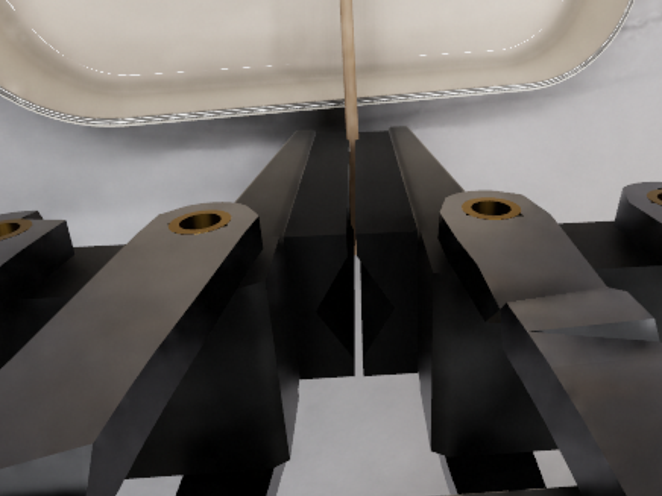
The vector from the surface at column 404, row 153 to the surface at column 371, row 389 has a length of 85 millimeters.
Seen from the camera, the surface at column 404, row 153 lies at a depth of 84 millimeters.
Of the surface at column 495, row 113 and the surface at column 495, row 291, the more distant from the viewpoint is the surface at column 495, row 113.
In the comparison between the surface at column 217, row 393 and the surface at column 553, row 334, the closer to the camera is the surface at column 553, row 334.
The estimated depth of the surface at column 214, row 411 from the camera is 54 millimeters.
The depth of the surface at column 371, row 389 is 145 millimeters.
Straight-line distance, the surface at column 217, row 393 to the surface at column 495, row 113: 107 millimeters.
Measured in 3D, the distance from the surface at column 495, row 291 to the surface at column 214, row 411 is 33 millimeters.
